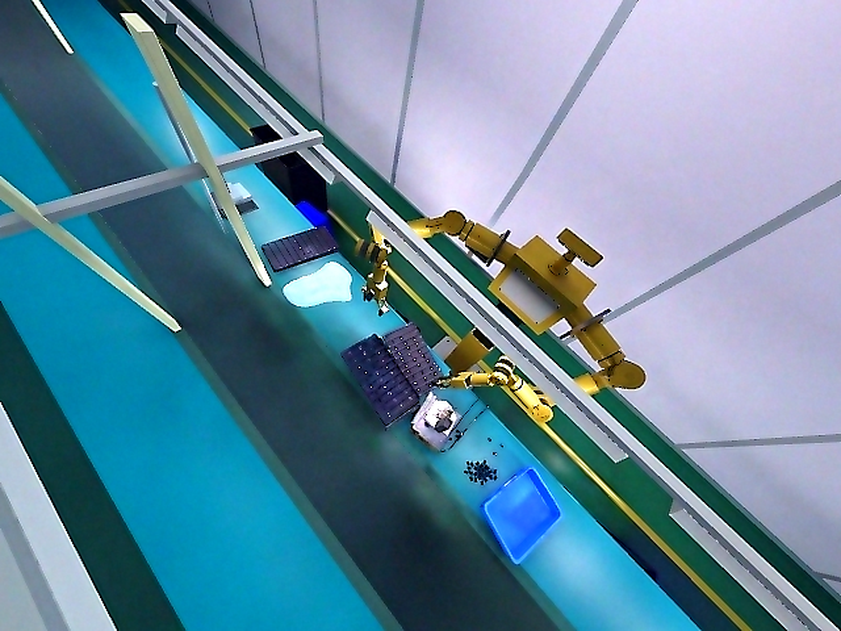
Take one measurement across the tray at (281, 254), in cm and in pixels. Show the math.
Real size: about 37.1 cm
Opposite edges: (268, 258), (332, 237)
Size in pixels = sqrt((332 - 268)^2 + (258 - 237)^2) = 67 px
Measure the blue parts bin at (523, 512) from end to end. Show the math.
Real size: about 31.0 cm
Opposite edges: (496, 536), (549, 490)
Size in pixels = sqrt((549 - 496)^2 + (536 - 490)^2) = 70 px
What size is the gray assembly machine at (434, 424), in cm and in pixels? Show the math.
Real size: about 21.0 cm
Opposite edges: (423, 443), (448, 403)
Size in pixels = sqrt((448 - 423)^2 + (443 - 403)^2) = 47 px
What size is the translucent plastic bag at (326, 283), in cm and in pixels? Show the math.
Real size: about 35.7 cm
Opposite edges: (282, 289), (351, 280)
Size in pixels = sqrt((351 - 282)^2 + (289 - 280)^2) = 70 px
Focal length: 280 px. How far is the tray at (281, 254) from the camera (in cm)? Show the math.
Depth = focal length * real size / size in pixels = 280 * 37.1 / 67 = 155.0 cm
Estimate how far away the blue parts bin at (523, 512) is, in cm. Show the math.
Depth = focal length * real size / size in pixels = 280 * 31.0 / 70 = 124.0 cm
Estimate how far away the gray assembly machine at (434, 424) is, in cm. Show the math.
Depth = focal length * real size / size in pixels = 280 * 21.0 / 47 = 125.1 cm
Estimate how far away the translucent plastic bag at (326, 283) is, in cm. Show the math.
Depth = focal length * real size / size in pixels = 280 * 35.7 / 70 = 142.8 cm
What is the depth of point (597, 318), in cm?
102.8
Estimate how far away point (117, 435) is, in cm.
104.4
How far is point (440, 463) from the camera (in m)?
1.246
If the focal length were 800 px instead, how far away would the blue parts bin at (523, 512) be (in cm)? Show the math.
Depth = focal length * real size / size in pixels = 800 * 31.0 / 70 = 354.3 cm
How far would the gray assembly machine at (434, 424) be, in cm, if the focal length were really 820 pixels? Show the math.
Depth = focal length * real size / size in pixels = 820 * 21.0 / 47 = 366.4 cm
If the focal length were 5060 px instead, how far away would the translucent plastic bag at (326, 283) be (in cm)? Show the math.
Depth = focal length * real size / size in pixels = 5060 * 35.7 / 70 = 2580.6 cm
